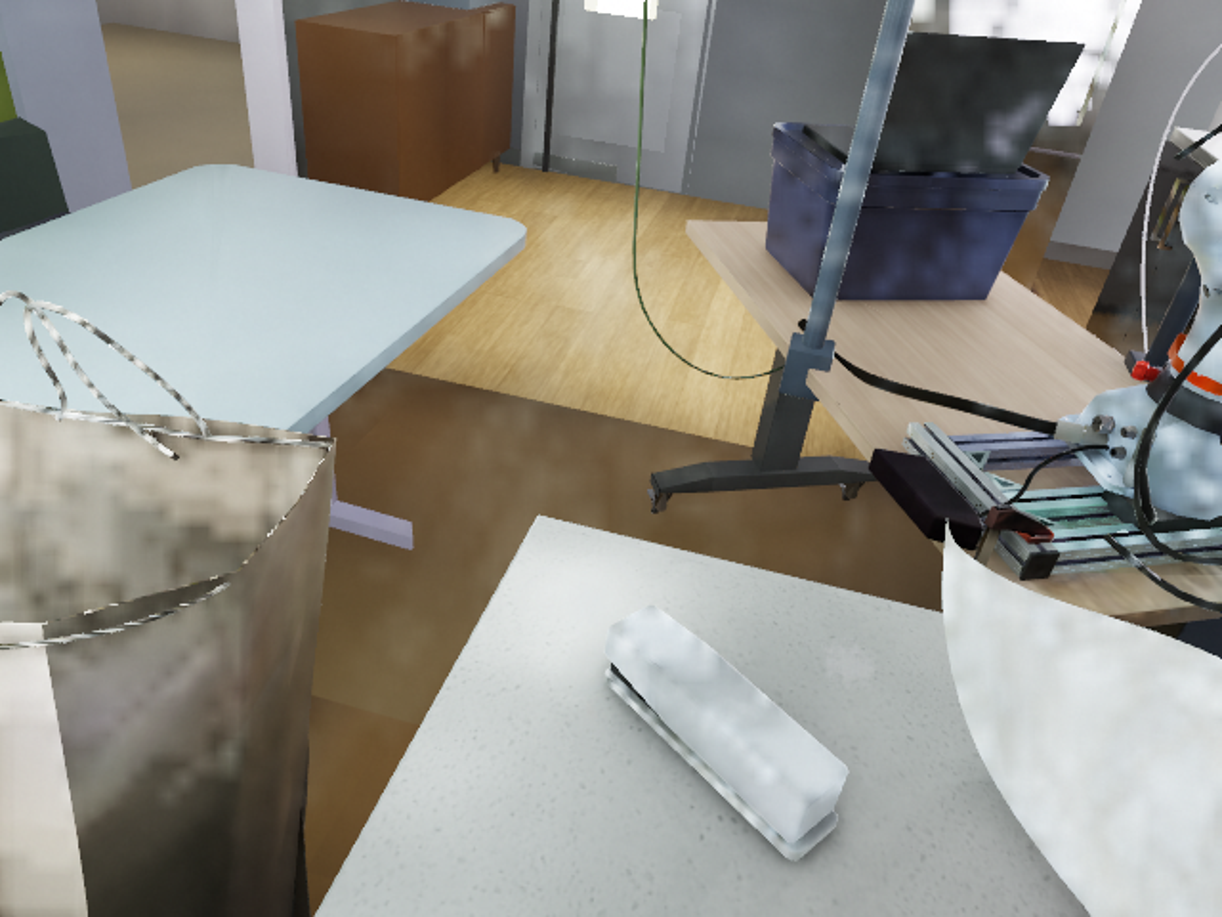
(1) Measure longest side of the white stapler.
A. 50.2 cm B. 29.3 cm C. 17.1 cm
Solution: C. 17.1 cm
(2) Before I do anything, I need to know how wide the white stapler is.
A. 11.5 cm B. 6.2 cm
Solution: B. 6.2 cm
